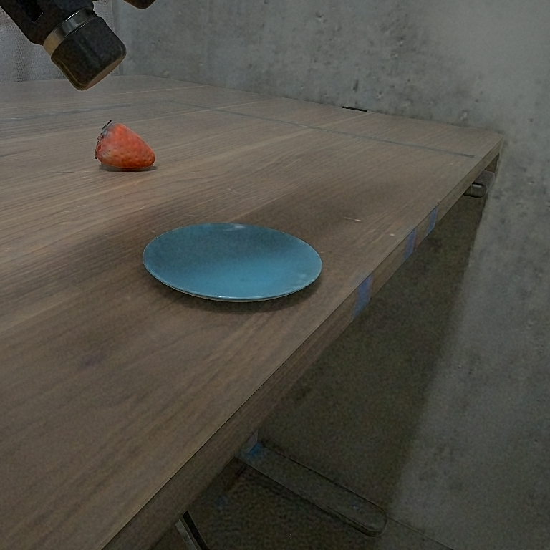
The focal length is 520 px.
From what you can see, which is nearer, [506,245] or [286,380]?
[286,380]

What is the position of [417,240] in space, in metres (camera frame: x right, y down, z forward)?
(0.113, -0.027, 0.411)

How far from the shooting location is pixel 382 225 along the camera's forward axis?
0.385 meters

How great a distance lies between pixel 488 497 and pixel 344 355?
1.301 ft

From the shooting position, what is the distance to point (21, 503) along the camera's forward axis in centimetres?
14.9

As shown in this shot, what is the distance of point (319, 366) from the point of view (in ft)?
3.743

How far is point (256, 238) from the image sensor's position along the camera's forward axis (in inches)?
12.96

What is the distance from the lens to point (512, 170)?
81.8 cm

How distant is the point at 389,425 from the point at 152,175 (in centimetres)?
84.0

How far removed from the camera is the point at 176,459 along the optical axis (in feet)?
0.552

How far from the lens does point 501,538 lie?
105.3 centimetres

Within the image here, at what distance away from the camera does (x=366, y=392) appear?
1101mm

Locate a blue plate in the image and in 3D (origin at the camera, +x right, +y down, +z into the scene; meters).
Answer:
[190,262], at (-0.048, -0.007, 0.294)

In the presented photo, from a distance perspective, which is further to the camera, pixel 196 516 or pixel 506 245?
pixel 196 516

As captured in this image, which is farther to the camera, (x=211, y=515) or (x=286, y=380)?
(x=211, y=515)

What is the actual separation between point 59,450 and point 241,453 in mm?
1182

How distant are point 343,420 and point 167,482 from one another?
104.6 cm

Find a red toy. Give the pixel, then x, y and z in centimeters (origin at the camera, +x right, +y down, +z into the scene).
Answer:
(130,150), at (-12.3, -10.6, 44.1)

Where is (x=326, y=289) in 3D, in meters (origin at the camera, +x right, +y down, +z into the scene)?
(0.028, 0.008, 0.284)
